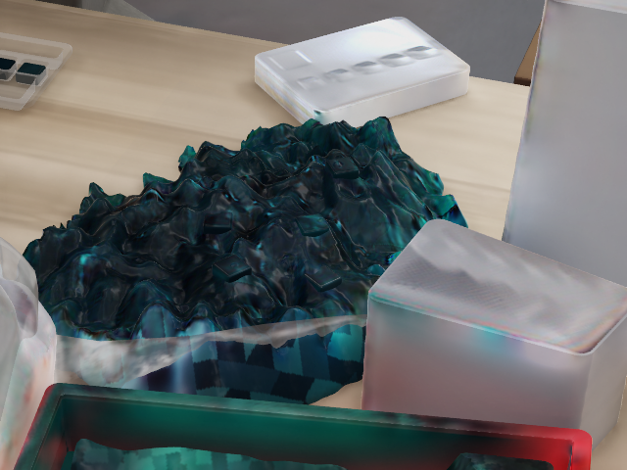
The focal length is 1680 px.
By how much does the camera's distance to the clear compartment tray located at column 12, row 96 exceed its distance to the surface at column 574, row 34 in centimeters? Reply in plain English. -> The distance from the camera to the clear compartment tray located at column 12, row 96 exceeds that to the surface at column 574, row 34 by 37.7 centimetres.
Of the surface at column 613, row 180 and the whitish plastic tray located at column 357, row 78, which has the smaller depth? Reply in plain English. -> Comparing the surface at column 613, row 180 and the whitish plastic tray located at column 357, row 78, the smaller distance from the camera belongs to the surface at column 613, row 180.
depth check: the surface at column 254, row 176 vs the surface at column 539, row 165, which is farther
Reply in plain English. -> Between the surface at column 254, row 176 and the surface at column 539, row 165, the greater distance from the camera belongs to the surface at column 254, row 176.
